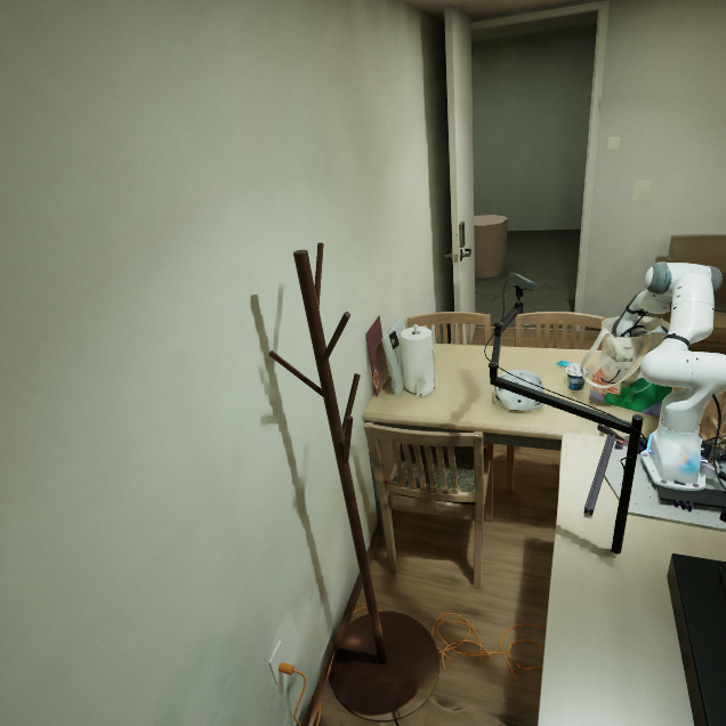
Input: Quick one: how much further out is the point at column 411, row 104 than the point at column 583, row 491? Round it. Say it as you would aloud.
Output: Four feet
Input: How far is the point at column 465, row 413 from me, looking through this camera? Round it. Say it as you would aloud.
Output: Seven feet
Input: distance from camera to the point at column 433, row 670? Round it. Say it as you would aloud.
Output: Seven feet
